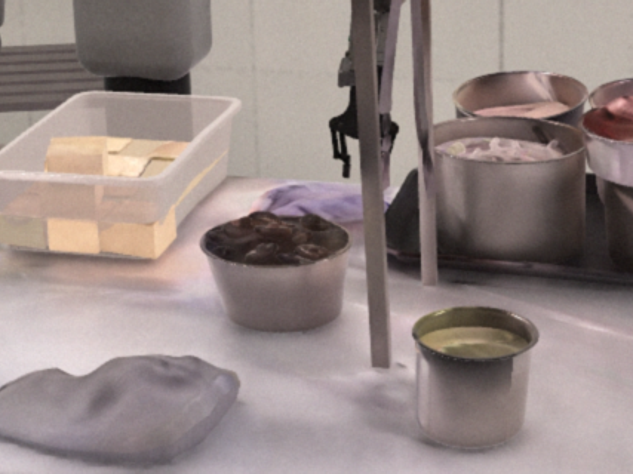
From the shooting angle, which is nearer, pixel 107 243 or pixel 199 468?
pixel 199 468

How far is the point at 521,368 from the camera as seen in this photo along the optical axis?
206.3 centimetres

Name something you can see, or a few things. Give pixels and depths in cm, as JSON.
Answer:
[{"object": "grey towel", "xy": [63, 418], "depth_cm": 212.9}, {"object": "steel container", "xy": [452, 415], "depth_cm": 206.9}, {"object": "clear plastic tub", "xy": [39, 202], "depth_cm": 260.3}, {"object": "small steel pot", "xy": [263, 291], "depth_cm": 235.0}]

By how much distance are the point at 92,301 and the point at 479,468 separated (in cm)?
62.7

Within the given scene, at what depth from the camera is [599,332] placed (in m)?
2.354

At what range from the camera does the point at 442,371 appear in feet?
6.743

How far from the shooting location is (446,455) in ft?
6.813

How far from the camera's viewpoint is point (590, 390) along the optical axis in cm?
221.1

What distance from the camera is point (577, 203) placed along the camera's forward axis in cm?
253.2

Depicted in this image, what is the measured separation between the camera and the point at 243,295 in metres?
2.363

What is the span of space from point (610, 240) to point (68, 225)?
66.9 centimetres

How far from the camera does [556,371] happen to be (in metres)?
2.259

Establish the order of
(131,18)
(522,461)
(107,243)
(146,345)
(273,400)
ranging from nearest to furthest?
(522,461), (273,400), (146,345), (107,243), (131,18)

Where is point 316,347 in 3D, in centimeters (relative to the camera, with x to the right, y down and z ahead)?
(0.0, 12.4, 233.6)

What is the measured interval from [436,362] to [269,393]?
0.796 feet

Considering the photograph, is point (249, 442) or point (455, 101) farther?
point (455, 101)

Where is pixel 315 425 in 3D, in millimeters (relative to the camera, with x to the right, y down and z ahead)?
(-2, 194, 2148)

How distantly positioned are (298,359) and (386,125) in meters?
0.287
